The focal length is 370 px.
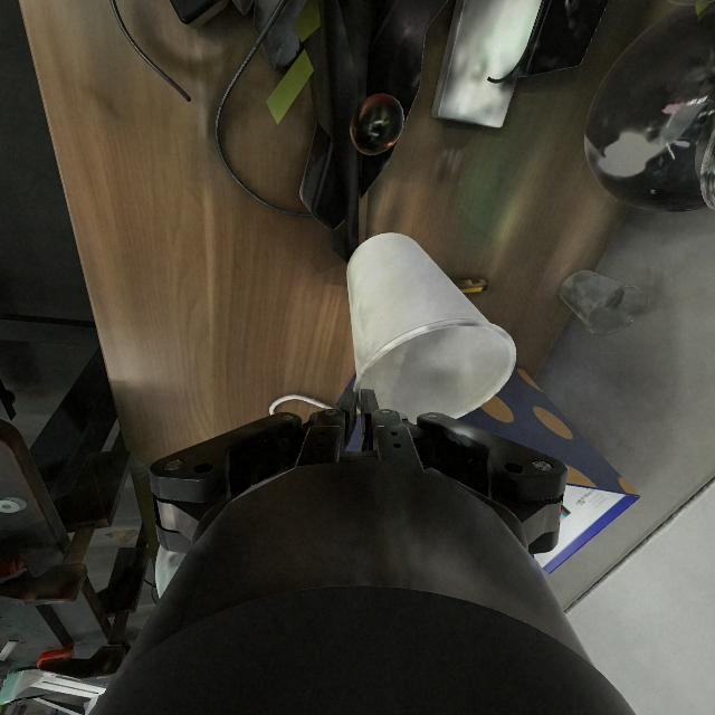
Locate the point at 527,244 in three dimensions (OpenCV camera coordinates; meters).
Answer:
(0.207, -0.138, 0.450)

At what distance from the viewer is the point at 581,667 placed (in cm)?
3.9

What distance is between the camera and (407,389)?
0.247 m

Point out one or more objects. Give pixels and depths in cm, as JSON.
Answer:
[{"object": "clear cup", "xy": [611, 310], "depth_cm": 47.7}]

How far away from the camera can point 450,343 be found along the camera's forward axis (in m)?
0.254

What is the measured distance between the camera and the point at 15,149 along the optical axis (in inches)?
30.47

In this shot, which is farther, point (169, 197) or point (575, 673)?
point (169, 197)

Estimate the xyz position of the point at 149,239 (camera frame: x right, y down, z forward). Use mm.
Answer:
(-207, -117, 369)

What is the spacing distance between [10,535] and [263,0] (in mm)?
538

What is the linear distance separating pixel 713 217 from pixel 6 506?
78.7 cm

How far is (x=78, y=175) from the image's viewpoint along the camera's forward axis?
0.328m

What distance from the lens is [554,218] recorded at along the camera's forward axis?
0.437 m

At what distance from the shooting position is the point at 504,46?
0.312 meters

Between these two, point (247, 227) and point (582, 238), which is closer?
point (247, 227)

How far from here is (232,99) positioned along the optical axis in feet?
1.042

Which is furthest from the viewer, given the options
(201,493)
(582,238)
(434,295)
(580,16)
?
(582,238)

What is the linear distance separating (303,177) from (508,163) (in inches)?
8.55

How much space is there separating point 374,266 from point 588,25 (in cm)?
29.0
